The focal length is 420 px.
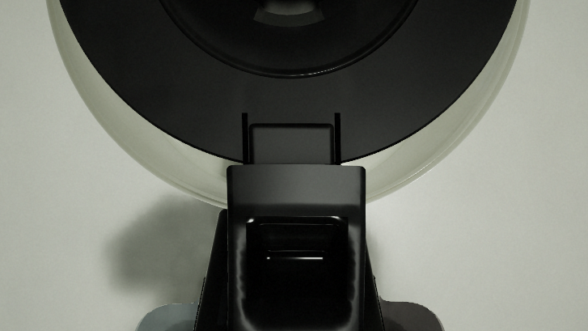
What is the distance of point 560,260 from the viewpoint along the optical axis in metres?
0.245

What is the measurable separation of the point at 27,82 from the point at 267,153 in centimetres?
21.8

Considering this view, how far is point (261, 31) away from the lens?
0.274 feet

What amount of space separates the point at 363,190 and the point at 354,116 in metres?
0.015

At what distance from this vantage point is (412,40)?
0.083 meters

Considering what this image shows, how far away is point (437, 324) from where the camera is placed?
85 mm

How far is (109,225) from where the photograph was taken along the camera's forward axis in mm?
241

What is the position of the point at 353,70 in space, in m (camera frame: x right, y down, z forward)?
(0.012, -0.019, 0.083)

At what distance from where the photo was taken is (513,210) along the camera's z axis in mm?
243

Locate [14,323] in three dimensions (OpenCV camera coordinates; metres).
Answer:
(-0.163, 0.092, 0.243)

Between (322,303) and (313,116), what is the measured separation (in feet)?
0.121

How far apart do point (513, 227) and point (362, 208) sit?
20.0 cm

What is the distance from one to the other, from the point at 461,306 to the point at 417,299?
2.6 cm

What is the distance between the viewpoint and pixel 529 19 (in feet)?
0.783

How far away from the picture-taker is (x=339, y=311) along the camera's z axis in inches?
3.19

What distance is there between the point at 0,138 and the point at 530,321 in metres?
0.323

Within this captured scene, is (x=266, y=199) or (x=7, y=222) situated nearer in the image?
(x=266, y=199)

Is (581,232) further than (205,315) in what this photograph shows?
Yes

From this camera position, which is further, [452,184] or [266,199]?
[452,184]

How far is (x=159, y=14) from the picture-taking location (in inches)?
3.22

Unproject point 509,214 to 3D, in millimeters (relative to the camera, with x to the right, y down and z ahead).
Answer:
(124, 28, 243)
